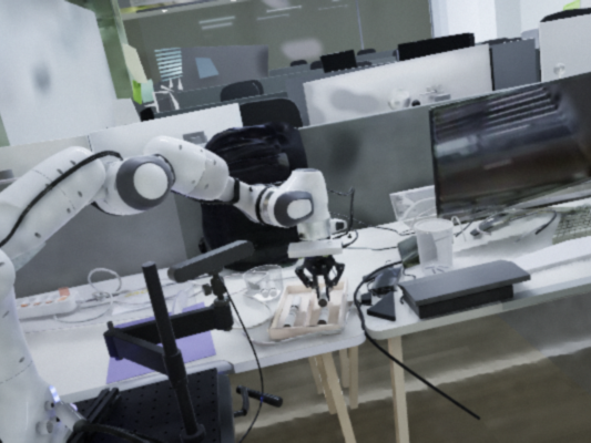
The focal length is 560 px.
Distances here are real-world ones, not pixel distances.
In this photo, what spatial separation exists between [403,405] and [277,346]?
1.387 ft

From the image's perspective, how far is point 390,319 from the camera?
136.4cm

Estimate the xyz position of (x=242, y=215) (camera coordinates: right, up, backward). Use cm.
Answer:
(-17.3, 2.0, -183.0)

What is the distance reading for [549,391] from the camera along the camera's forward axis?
2.108 m

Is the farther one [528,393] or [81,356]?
[528,393]

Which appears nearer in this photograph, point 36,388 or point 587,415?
point 36,388

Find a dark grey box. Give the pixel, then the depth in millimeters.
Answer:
[483,279], 1382 millimeters

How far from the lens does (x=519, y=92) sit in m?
1.637

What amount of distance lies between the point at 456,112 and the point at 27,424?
1.295 metres

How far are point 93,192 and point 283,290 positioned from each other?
679 mm

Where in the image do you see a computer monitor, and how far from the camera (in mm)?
(551, 136), 1713 mm

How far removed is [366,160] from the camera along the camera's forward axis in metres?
2.044

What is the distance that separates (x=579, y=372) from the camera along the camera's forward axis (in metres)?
2.184

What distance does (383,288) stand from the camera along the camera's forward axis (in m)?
1.506

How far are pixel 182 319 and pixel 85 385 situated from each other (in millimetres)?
398

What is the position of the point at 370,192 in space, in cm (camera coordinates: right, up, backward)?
(28.3, 11.0, -208.4)

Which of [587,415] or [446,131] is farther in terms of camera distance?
[587,415]

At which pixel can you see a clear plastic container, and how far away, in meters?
[430, 253], 1.546 meters

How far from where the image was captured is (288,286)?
160.9 centimetres

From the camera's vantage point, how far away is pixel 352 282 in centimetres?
162.1
